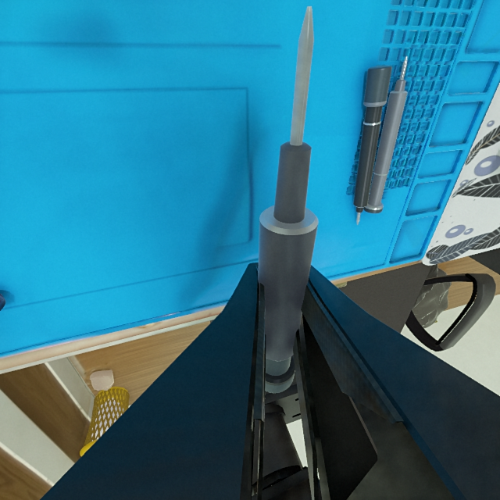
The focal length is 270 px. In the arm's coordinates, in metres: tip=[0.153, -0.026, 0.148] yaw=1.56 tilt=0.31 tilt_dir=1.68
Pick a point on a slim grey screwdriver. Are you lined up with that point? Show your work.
Slim grey screwdriver: at (389, 125)
Going straight down, the gripper lands at: (215, 181)
Offset right in the image ~ 0.117 m
Offset up in the image ~ 0.027 m
Image right, in the arm's axes = (cos(yaw), sin(yaw)) = (cos(1.56), sin(1.56)) = (0.011, 1.000)
Image up, in the arm's axes = (-sin(yaw), cos(yaw)) = (-1.000, 0.011)
Move = offset right * image right + offset up * image up = 0.117 * (0.011, 1.000) + 0.027 * (-1.000, 0.011) = (-0.026, 0.117) m
New position = tip + move = (0.153, -0.026) + (-0.026, 0.117) = (0.127, 0.091) m
Distance to move = sqrt((-0.026)**2 + 0.117**2) = 0.120 m
Lined up (within 0.02 m)? 0.120 >= 0.02, so no
